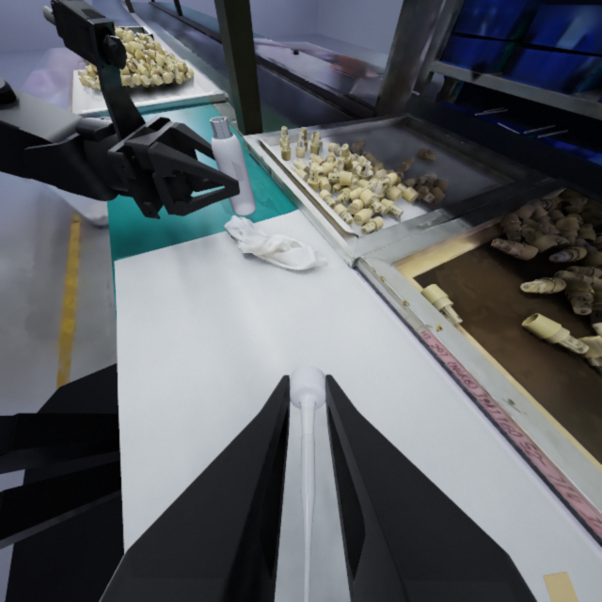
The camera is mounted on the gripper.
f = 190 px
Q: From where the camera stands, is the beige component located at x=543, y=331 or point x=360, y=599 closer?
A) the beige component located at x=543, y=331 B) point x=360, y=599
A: B
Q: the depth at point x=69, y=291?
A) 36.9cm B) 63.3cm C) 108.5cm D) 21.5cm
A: C
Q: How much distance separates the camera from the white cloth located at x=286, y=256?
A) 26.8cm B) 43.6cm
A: A
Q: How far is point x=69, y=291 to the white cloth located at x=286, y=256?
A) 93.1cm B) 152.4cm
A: B
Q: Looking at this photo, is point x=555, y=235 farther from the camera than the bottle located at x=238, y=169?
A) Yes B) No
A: A
